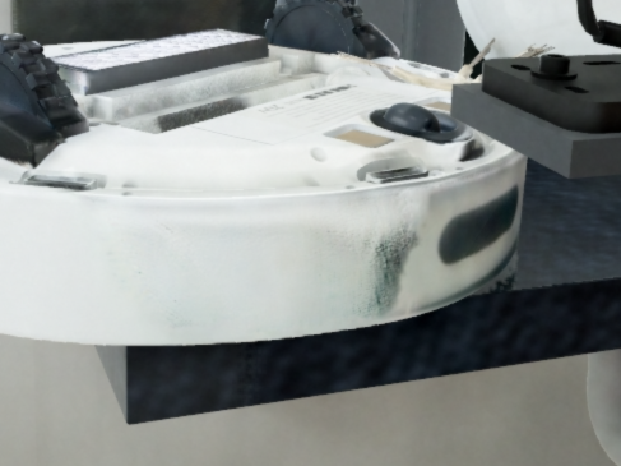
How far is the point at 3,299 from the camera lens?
471 millimetres

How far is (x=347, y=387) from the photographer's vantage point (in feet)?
1.73

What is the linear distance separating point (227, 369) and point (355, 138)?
0.382ft

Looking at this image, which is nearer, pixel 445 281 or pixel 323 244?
pixel 323 244

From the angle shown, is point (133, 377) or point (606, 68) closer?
point (606, 68)

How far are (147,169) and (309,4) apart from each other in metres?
0.26

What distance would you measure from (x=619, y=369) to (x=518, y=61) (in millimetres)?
619

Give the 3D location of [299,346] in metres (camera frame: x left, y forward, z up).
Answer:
(0.005, 0.511, -0.051)

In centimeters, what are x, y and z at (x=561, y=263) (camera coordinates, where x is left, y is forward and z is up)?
(-13.0, 58.0, -1.6)

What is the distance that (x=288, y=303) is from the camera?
470 millimetres

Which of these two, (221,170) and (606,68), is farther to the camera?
(221,170)

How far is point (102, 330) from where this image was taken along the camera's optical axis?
466 millimetres

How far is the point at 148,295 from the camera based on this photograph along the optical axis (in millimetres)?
459

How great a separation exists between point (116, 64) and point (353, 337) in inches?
7.48

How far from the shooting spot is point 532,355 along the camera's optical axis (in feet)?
1.84

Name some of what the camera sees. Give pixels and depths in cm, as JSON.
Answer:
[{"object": "white robot vacuum", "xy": [125, 216], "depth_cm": 44.6}, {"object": "pleated filter", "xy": [161, 67], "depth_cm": 59.8}]

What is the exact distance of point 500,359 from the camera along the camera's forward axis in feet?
1.82

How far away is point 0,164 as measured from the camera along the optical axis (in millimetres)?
478
